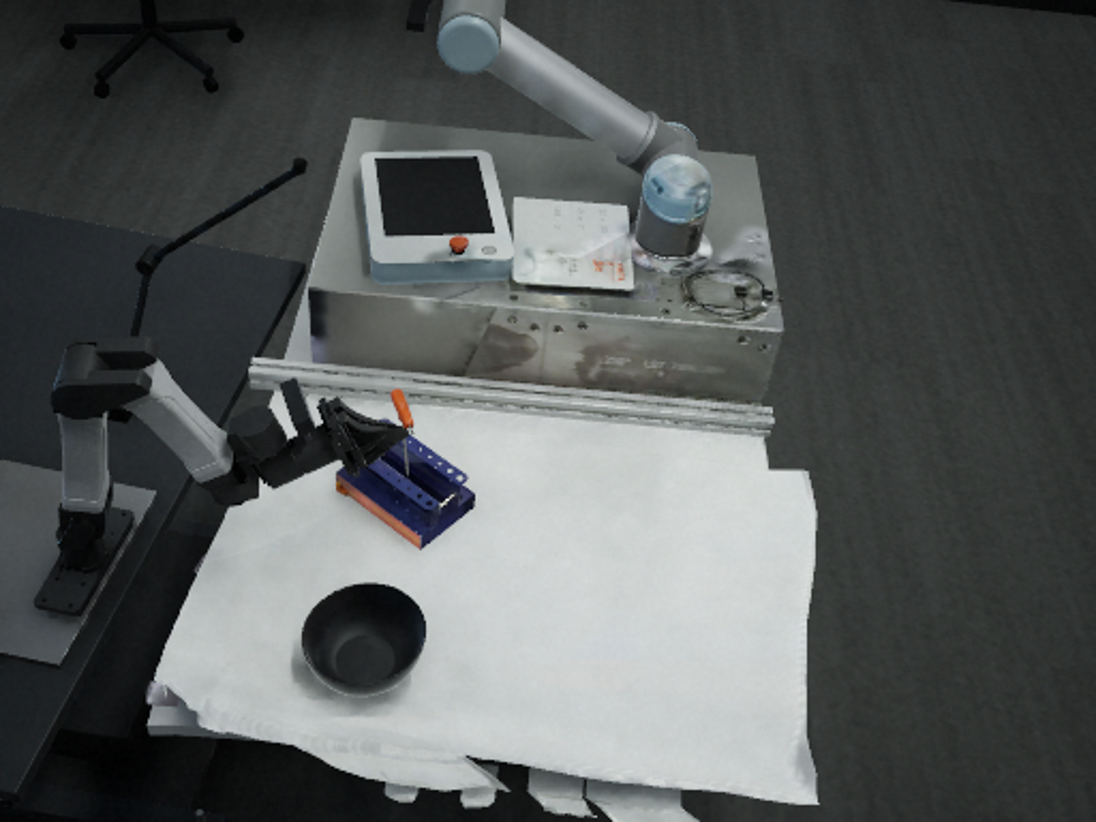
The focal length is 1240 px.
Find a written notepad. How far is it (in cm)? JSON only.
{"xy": [546, 242], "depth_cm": 211.0}
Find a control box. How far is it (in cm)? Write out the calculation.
Pixel: (444, 208)
Edge pixels: (366, 219), (504, 214)
Size in the image = √((504 − 366)² + (219 − 214)²) = 138 px
Real size ≈ 23.5 cm
Depth = focal length × real size ÷ size in the image = 1240 × 23.5 ÷ 138 = 211.2 cm
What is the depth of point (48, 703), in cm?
172.2
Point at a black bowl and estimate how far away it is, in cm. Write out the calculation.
Pixel: (379, 619)
Edge pixels: (302, 638), (425, 638)
Size in the image = 425 − 302 = 123 px
Real size ≈ 16.9 cm
Depth = focal length × real size ÷ size in the image = 1240 × 16.9 ÷ 123 = 170.4 cm
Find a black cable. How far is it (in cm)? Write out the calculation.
Pixel: (741, 290)
Edge pixels: (685, 293), (772, 293)
Size in the image = 772 − 685 = 87 px
Real size ≈ 15.1 cm
Depth = focal length × real size ÷ size in the image = 1240 × 15.1 ÷ 87 = 215.2 cm
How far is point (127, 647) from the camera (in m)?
2.517
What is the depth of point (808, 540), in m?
1.974
